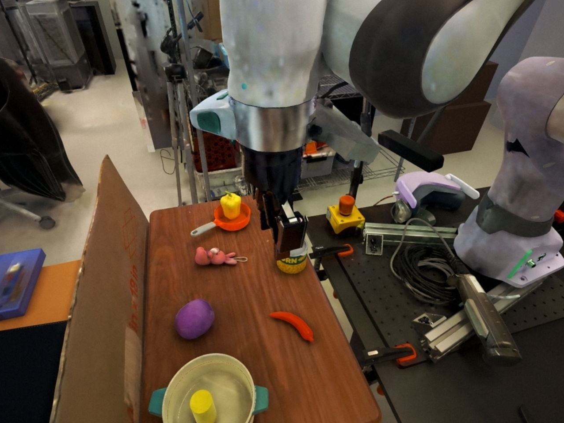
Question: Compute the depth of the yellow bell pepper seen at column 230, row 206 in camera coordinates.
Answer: 770 mm

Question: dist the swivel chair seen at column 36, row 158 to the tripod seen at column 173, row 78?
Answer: 918 mm

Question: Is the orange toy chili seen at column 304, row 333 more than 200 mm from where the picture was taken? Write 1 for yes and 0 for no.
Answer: 1

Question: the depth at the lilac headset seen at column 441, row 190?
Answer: 889 mm

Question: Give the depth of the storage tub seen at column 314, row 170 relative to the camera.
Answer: 2044 mm

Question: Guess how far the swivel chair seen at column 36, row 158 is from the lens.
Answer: 1689 mm

